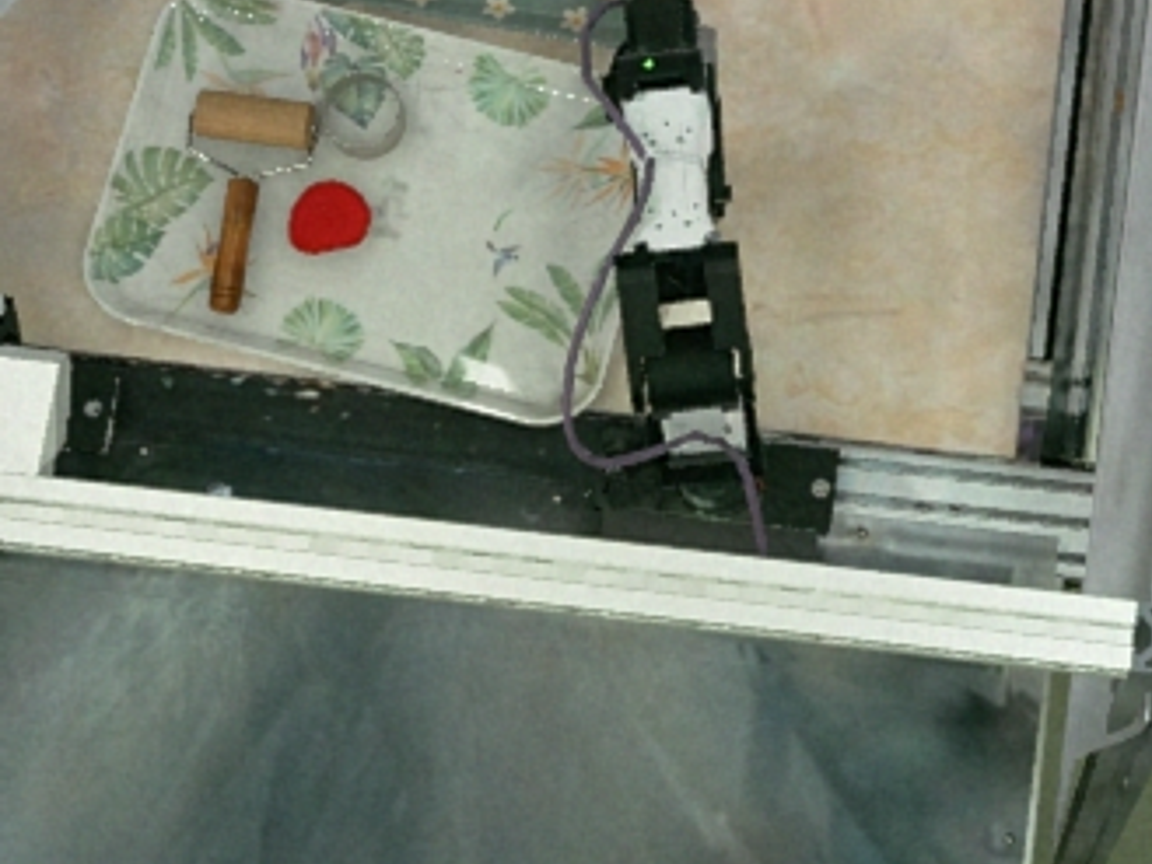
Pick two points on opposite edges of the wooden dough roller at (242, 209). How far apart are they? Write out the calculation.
Physical size ≈ 18.9 cm
Edge pixels: (230, 314), (257, 94)
Apparent size = √((257 − 230)² + (314 − 94)²) = 222 px
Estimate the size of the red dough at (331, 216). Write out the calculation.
Physical size ≈ 6.7 cm
Edge pixels: (291, 216), (370, 216)
Apparent size = 370 − 291 = 79 px
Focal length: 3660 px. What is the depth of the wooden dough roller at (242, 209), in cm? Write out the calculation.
Depth = focal length × physical size / apparent size = 3660 × 18.9 / 222 = 311.6 cm
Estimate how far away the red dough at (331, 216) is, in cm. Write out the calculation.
Depth = focal length × physical size / apparent size = 3660 × 6.7 / 79 = 310.4 cm
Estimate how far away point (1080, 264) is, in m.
3.169
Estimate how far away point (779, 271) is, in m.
3.119
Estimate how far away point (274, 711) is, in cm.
304.1
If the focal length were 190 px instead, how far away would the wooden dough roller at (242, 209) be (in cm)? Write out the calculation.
Depth = focal length × physical size / apparent size = 190 × 18.9 / 222 = 16.2 cm
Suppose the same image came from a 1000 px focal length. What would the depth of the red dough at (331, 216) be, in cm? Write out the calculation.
Depth = focal length × physical size / apparent size = 1000 × 6.7 / 79 = 84.8 cm
